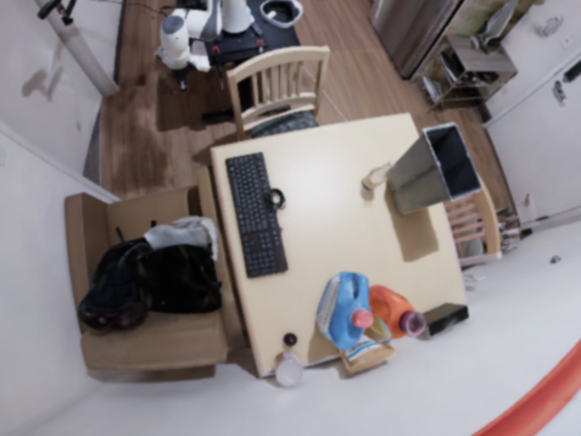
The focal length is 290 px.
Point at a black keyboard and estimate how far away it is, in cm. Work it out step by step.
Position in the image: (261, 212)
Edges: (249, 154), (272, 273)
Apparent size = sqrt((272 - 249)^2 + (273 - 154)^2) = 121 px
Real size: about 44.2 cm
Distance from the camera = focal length * real size / apparent size = 290 * 44.2 / 121 = 105.9 cm
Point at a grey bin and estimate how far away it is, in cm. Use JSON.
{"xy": [433, 167], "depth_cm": 79.0}
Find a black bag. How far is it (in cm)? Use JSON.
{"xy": [194, 286], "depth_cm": 93.7}
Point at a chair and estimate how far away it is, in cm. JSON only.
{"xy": [493, 245], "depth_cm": 96.4}
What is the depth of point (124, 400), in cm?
76.7
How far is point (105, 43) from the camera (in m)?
1.820
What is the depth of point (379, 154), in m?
1.139
